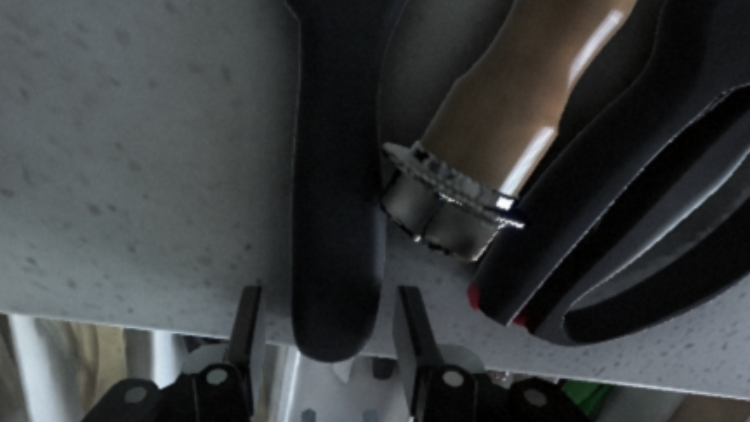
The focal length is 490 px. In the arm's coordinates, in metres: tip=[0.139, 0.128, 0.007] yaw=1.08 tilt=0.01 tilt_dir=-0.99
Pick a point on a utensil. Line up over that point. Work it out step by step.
Utensil: at (6, 372)
Going straight down, the gripper lands at: (330, 291)
Gap right in the image: about -0.241 m
Gap up in the image: about -0.169 m
Image right, in the arm's axes = (cos(yaw), sin(yaw)) = (cos(1.08), sin(1.08)) = (0.471, 0.882)
Image up, in the arm's axes = (-sin(yaw), cos(yaw)) = (-0.882, 0.471)
Move = gap right * image right + gap up * image up = -0.241 * (0.471, 0.882) + (-0.169) * (-0.882, 0.471) = (0.036, -0.292) m
Target = tip + move = (0.139, 0.128) + (0.036, -0.292) = (0.175, -0.164) m
Length of the move = sqrt(0.036^2 + (-0.292)^2) = 0.294 m
Lined up before moving (within 0.02 m)? 0.294 >= 0.02, so no
